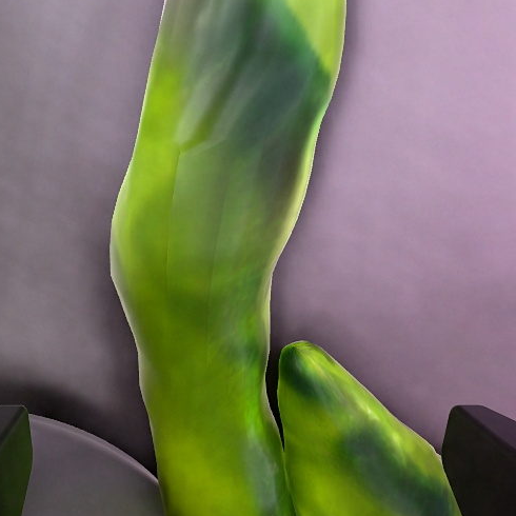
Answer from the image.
Reaching the green pepper near (273,94) means the fingers travel 6 millimetres right, 41 millimetres up and 27 millimetres forward.
From the fingertips, the distance to the point at (427,298) comes to 74 millimetres.
Measured along the approach axis, the fingertips are short of the point at (378,101) by 51 millimetres.
Along the gripper's own axes, the point at (112,119) is offset from the fingertips by 23 millimetres left, 29 millimetres up and 61 millimetres forward.
For the jaws to point directly at the point at (378,101), the camera frame direction is up.
